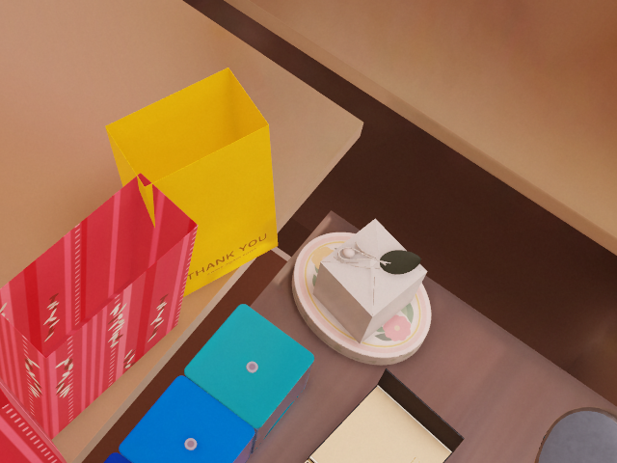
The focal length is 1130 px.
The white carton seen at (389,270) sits 146 centimetres from the camera.
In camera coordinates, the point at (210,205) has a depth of 134 centimetres.
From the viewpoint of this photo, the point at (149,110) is 129 centimetres away.
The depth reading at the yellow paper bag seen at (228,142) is 143 centimetres.
